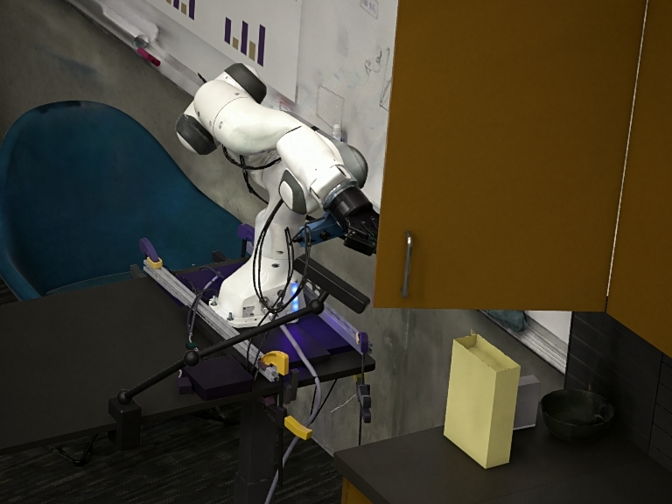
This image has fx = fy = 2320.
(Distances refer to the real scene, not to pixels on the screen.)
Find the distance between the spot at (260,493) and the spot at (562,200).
1.42 metres

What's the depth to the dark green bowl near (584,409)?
5.12 metres

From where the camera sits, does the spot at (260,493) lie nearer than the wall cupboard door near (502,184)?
No

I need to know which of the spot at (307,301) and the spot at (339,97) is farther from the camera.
The spot at (339,97)

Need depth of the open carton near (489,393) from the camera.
4.84 metres

